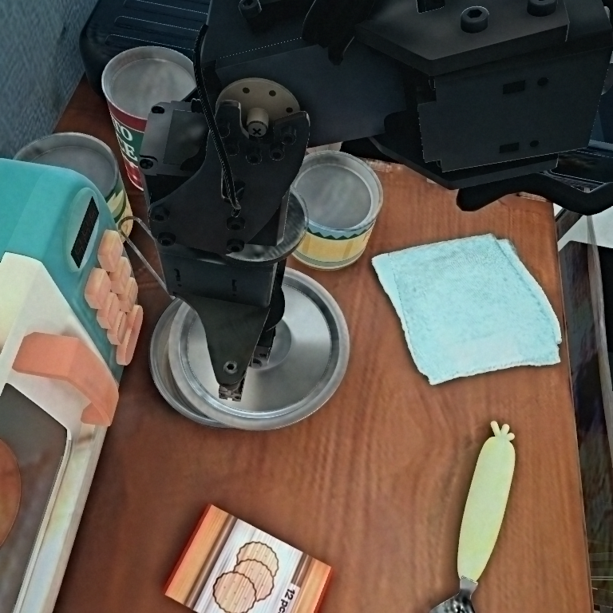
Q: Which is the more faraway one, the light teal cloth at column 450, row 334 or the yellow green handled utensil at column 490, row 466?
A: the light teal cloth
Q: How far would I have to move to get from the yellow green handled utensil at column 490, row 466 to the light teal cloth at column 450, row 334 in a straight line, in m?
A: about 0.093 m
Q: how far away is the surface at column 168, row 316 from the camera in this shot
Report lengths in m.
A: about 0.320 m
Q: Which has more distance from the camera: the surface at column 499, row 503 or the surface at column 226, row 110?
A: the surface at column 499, row 503
Q: What distance is the surface at column 114, row 504 from the camera at, in m?
A: about 0.294 m
Q: Out of the surface at column 438, row 563 and the surface at column 504, row 165, which one is the farther away?
A: the surface at column 438, row 563
Q: From the camera, how far is the surface at column 376, row 121, in m?
A: about 0.129 m
